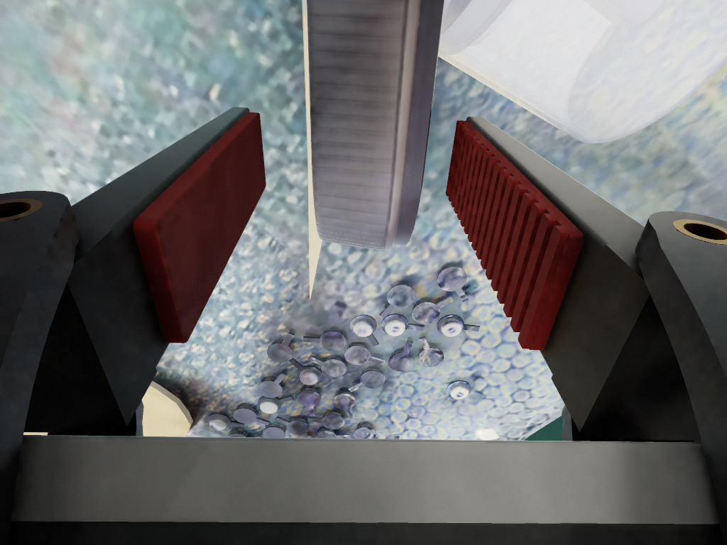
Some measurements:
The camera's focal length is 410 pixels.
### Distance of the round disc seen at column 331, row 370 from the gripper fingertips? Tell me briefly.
My estimate: 6.5 inches.

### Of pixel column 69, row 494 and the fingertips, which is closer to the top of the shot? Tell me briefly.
The fingertips are nearer the top of the shot than pixel column 69, row 494.

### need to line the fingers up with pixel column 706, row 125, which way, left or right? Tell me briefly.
Right, I think.

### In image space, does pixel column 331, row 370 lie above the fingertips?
No.

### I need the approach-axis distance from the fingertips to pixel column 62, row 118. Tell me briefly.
2.5 inches or so.

